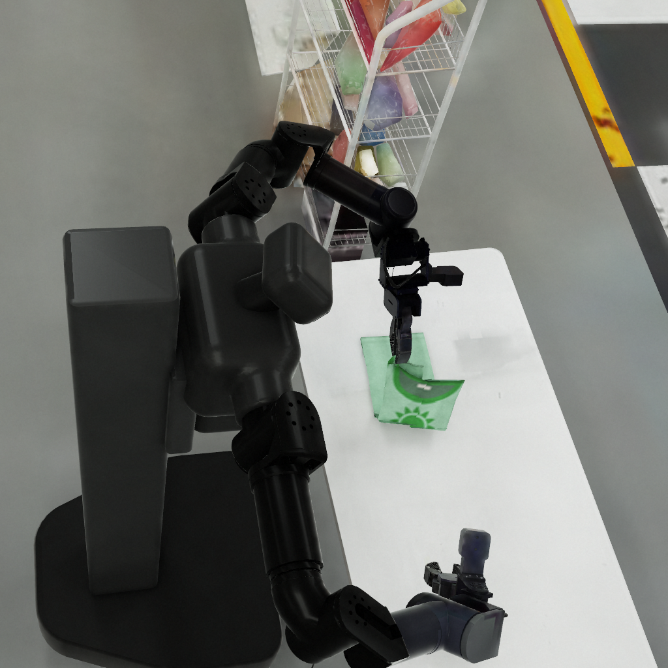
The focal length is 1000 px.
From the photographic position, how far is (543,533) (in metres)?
2.240

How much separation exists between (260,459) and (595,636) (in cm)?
99.3

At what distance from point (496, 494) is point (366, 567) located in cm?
35.6

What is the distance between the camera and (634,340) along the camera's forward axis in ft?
11.518

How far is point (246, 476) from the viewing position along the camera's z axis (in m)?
2.706

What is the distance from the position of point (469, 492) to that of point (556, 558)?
23.5 cm

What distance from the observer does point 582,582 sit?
2.189 meters

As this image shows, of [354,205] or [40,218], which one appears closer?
[354,205]

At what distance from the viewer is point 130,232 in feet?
5.031

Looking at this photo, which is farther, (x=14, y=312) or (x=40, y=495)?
(x=14, y=312)

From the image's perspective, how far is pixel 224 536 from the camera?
2.601m

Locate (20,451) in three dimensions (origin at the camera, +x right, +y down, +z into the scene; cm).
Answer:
(-92.5, 34.8, 296.3)

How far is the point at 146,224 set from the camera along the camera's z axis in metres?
3.473

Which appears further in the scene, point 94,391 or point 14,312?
point 14,312

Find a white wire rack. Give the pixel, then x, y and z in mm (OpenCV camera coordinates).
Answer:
(400,26), at (169, -785, 2561)

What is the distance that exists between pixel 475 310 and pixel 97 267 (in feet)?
4.179

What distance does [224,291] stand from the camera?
5.319 ft

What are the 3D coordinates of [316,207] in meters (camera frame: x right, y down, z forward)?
(-0.058, -0.428, 3.386)
